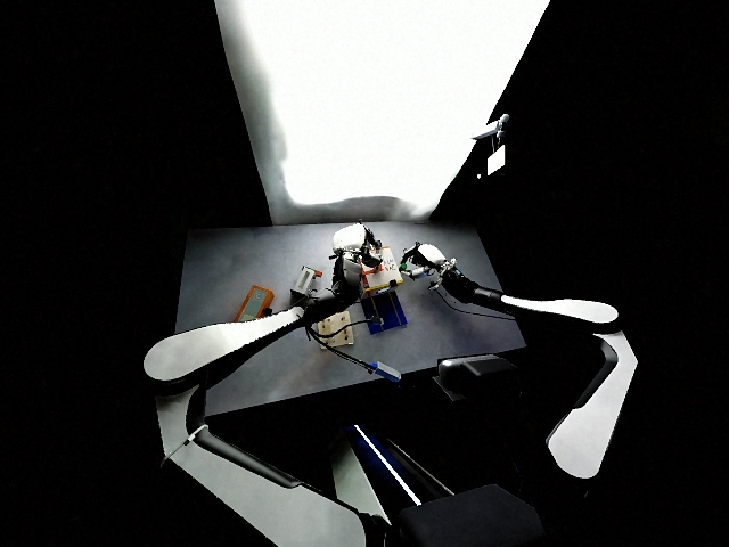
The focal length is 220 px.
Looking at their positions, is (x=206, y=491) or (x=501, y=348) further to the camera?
(x=501, y=348)

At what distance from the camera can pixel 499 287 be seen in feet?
3.130

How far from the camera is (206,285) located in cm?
72.1

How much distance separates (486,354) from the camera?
0.984ft

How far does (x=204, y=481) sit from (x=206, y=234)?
2.526 ft

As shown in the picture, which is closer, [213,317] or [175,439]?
[175,439]

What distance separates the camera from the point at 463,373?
251 mm

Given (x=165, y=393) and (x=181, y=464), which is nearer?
(x=181, y=464)

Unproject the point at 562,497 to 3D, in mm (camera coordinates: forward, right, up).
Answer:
(179, 157, -178)

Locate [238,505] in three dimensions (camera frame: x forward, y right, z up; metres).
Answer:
(0.221, -0.124, -0.228)

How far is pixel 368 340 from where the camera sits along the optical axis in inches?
29.72

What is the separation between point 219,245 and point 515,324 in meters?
1.153

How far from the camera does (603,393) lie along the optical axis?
35.3 centimetres

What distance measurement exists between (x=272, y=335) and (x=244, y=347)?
2.00 inches

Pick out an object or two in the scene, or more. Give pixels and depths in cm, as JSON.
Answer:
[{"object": "slotted box", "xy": [306, 284], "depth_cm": 74.0}]

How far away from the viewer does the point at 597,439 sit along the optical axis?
314mm

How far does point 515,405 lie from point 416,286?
0.661 m

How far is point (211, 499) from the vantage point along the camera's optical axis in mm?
222
